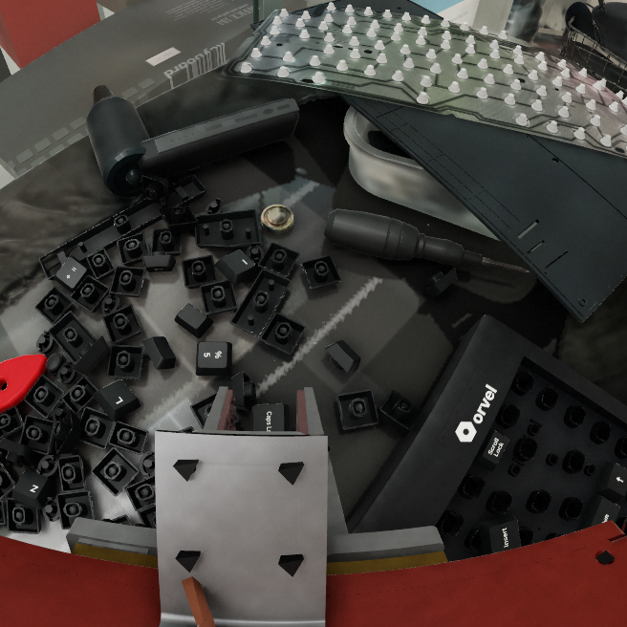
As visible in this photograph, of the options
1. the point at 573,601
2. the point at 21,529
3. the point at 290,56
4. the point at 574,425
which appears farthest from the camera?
the point at 290,56

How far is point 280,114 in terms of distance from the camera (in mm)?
264

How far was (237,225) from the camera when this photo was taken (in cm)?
26.4

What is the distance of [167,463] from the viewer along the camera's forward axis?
2.69 inches

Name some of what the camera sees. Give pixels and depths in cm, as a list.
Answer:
- black screwdriver [378,230]: 24.4 cm
- black keyboard bottom case [476,161]: 23.6 cm

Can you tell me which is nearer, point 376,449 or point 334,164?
point 376,449

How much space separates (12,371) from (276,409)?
137 mm

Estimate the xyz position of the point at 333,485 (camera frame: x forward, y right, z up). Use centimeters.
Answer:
(12.5, 0.6, -4.9)

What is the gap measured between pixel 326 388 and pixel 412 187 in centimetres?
12.6

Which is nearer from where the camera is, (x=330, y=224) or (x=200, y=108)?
(x=330, y=224)

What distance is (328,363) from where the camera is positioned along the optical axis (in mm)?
233

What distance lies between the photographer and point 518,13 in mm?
905

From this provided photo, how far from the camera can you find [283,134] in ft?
0.93

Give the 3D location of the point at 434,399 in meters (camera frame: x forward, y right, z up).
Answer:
(0.209, 0.056, -0.042)

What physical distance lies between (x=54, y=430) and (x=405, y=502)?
162mm

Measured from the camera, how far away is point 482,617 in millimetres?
67

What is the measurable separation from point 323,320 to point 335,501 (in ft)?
0.44

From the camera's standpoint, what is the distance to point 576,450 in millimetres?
197
